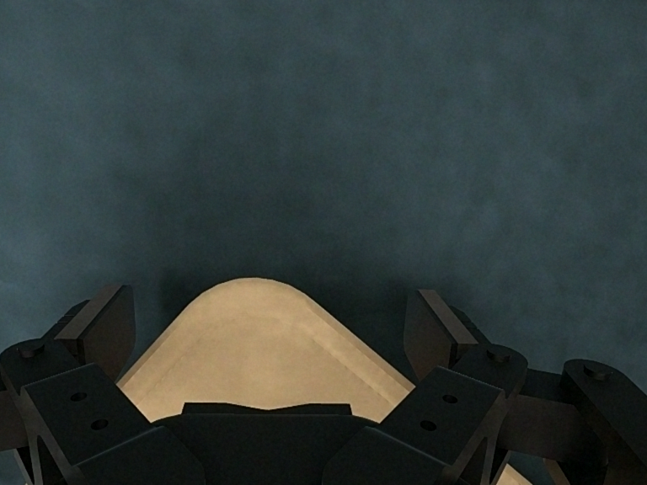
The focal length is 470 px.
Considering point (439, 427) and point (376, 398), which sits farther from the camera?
point (376, 398)

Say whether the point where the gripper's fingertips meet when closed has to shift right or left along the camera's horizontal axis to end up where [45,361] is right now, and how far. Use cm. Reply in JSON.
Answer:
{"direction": "left", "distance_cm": 4.0}

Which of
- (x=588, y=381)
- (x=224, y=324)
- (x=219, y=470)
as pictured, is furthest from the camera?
(x=224, y=324)

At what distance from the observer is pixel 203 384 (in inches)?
4.86

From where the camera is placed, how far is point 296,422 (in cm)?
8.1

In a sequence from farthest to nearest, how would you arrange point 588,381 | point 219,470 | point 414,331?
point 414,331, point 588,381, point 219,470

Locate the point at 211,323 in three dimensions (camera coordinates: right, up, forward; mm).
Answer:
(-28, -21, 115)

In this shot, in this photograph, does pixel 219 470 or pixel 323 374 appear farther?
pixel 323 374

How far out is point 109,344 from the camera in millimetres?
121

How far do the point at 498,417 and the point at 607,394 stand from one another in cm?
2.5

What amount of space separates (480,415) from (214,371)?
0.234ft

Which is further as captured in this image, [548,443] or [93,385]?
[548,443]

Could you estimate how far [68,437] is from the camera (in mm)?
65

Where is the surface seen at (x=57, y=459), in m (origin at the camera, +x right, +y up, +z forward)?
(-0.039, -0.032, 0.065)

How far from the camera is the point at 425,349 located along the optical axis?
0.131 metres

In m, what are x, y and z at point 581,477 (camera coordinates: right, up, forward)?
(0.053, -0.048, 0.099)

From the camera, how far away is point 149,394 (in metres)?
0.122

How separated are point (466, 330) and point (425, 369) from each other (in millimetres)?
19

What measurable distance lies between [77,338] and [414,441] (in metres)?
0.077

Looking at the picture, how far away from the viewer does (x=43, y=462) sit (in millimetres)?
77

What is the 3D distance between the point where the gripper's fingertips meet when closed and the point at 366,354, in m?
0.043

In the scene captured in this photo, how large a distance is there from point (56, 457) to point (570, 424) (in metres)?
0.096

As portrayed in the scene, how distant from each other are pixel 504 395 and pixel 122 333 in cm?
10.1

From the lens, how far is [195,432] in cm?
7.7

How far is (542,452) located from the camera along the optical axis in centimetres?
10.3

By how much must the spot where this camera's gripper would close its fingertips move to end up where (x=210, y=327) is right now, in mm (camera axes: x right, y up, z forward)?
(-12, 0, -36)
